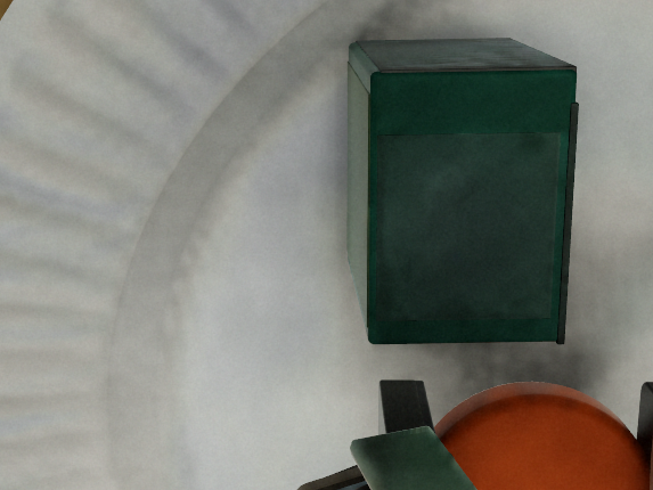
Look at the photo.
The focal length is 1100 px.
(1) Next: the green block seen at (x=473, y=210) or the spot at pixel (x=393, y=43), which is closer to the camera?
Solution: The green block seen at (x=473, y=210), I think.
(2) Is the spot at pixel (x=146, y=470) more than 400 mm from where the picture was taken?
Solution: No.
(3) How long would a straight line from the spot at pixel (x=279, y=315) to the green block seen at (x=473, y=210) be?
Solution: Roughly 56 mm in a straight line.
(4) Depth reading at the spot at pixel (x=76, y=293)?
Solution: I'd estimate 172 mm.
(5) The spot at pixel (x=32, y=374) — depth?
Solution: Somewhere near 175 mm.
